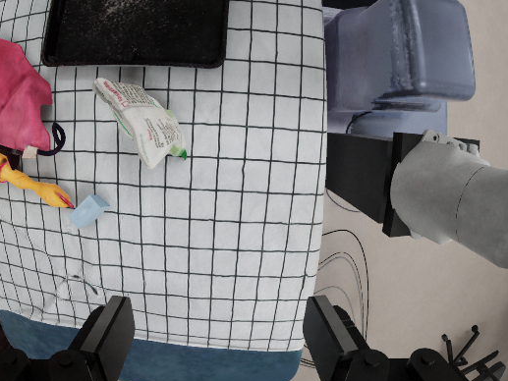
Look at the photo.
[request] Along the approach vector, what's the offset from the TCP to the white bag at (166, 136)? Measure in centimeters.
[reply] Around 20.3 centimeters to go.
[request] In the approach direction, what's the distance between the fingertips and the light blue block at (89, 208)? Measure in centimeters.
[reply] The light blue block at (89, 208) is 25.6 centimeters ahead.
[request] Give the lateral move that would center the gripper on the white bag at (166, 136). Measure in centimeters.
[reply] Should be 5.6 centimeters left.
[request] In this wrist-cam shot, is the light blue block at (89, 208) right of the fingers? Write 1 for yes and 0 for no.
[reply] 0
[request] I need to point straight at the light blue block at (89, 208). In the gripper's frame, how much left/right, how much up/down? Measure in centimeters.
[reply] The alignment correction needed for the light blue block at (89, 208) in the gripper's own frame is 17.9 centimeters left and 3.4 centimeters down.
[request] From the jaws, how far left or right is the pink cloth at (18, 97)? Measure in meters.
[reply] It's 0.307 meters left.
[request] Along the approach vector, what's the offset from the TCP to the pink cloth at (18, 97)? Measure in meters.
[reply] Around 0.266 meters to go.
